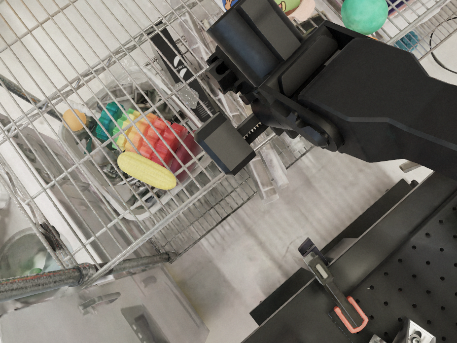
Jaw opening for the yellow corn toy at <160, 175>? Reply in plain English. I'd put it at 32 mm.
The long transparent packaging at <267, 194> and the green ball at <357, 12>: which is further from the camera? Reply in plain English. That would be the long transparent packaging.
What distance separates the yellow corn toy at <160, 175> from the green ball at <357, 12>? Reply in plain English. It comes to 371 mm.
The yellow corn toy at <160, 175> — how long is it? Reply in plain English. Probably 92 mm.
